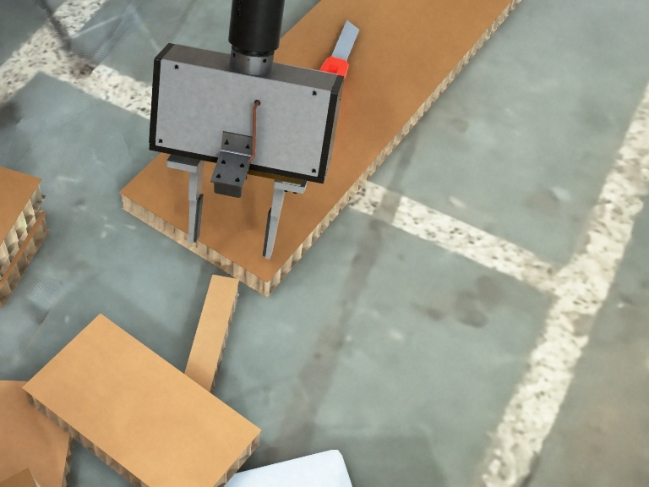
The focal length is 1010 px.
i need the depth for the red utility knife at 336,66
(Unit: centimetres) Tell me briefly.
The distance between the lens and the red utility knife at 336,66 is 110.4 cm.
i need the depth for the spot at 415,58
(Unit: centimetres) Tell me briefly.
The distance between the lens and the spot at 415,58 is 114.2 cm.
i need the depth for the narrow brown cardboard offcut at 213,315
(Unit: centimetres) Tell me briefly.
The distance between the lens and the narrow brown cardboard offcut at 213,315 is 92.5 cm.
i need the depth for the brown cardboard block at 128,432
(Unit: centimetres) Tell me briefly.
The distance between the lens and the brown cardboard block at 128,432 is 82.3 cm.
i need the depth for the spot at 149,305
(Unit: centimetres) Tell me briefly.
The distance between the lens and the spot at 149,305 is 95.6 cm.
i need the depth for the spot at 260,302
(Unit: centimetres) Tell me briefly.
The distance between the lens and the spot at 260,302 is 96.8 cm.
Let me know the depth of the spot at 526,204. (Unit: centimetres) Tell me briefly.
The camera sees the spot at 526,204 at a depth of 106.4 cm.
